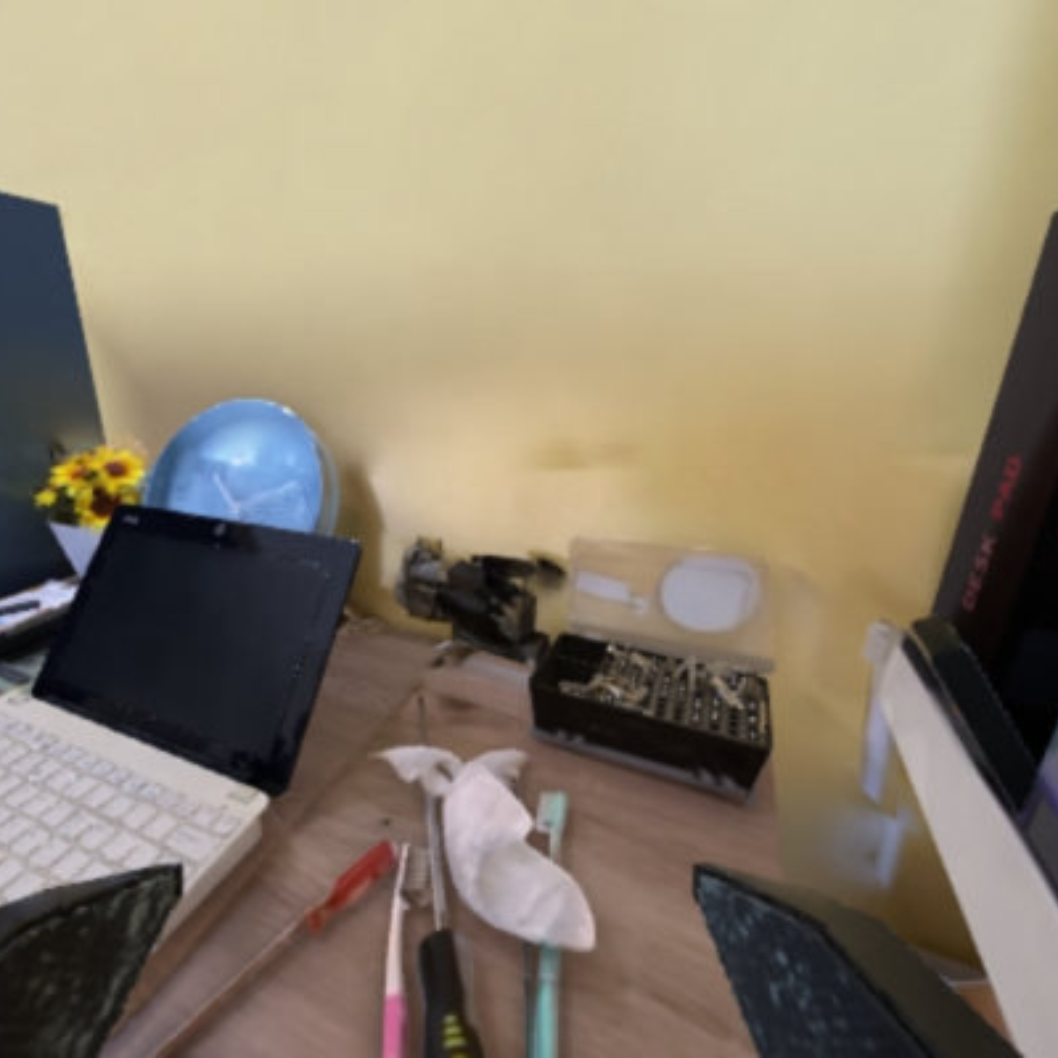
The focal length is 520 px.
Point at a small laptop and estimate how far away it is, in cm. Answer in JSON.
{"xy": [247, 673], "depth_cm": 35.4}
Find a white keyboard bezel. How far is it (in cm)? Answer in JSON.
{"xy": [186, 778], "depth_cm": 32.0}
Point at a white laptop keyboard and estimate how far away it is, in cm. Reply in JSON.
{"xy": [183, 837], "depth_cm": 28.2}
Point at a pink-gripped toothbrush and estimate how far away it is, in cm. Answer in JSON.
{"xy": [408, 876], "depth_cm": 27.5}
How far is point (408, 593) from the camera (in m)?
0.480
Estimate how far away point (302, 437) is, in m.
0.567
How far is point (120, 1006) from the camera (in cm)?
6.9
